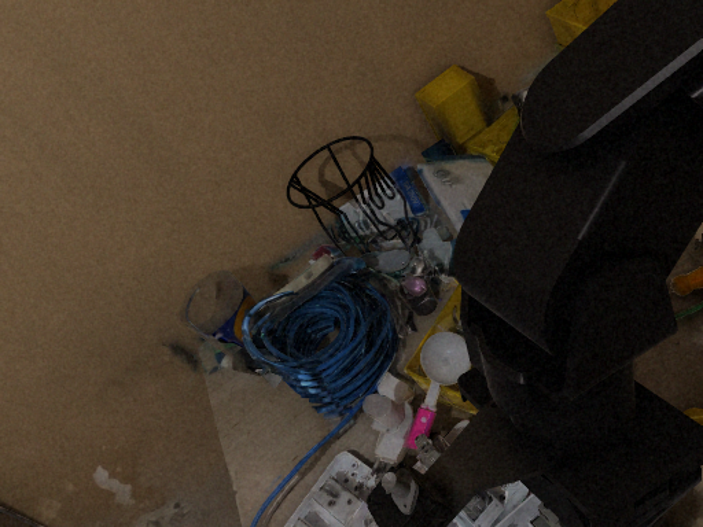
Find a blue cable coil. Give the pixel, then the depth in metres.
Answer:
(359,364), 0.567 metres

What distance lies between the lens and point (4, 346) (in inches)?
27.09

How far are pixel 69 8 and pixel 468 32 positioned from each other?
424 millimetres

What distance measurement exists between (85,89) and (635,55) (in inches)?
20.99

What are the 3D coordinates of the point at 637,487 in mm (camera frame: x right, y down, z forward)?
(116, 91, 249)

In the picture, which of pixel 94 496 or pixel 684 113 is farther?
pixel 94 496

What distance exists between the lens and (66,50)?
0.57 meters

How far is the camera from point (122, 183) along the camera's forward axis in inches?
25.55

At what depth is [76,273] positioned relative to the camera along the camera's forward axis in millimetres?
678

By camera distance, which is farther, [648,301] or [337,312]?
[337,312]

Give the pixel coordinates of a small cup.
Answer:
(416, 290)

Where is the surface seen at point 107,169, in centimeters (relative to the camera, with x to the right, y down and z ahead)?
(-25.1, -9.7, 63.6)

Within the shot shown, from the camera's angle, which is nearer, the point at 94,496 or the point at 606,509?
the point at 606,509

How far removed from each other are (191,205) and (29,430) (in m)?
0.35

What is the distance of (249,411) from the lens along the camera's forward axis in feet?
2.18

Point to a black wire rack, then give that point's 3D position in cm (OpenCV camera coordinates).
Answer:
(374, 168), at (2.2, -9.5, 61.1)

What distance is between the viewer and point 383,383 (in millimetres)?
576

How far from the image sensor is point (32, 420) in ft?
2.46

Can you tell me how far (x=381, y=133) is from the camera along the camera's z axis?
0.74 m

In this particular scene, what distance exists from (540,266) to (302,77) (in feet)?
1.66
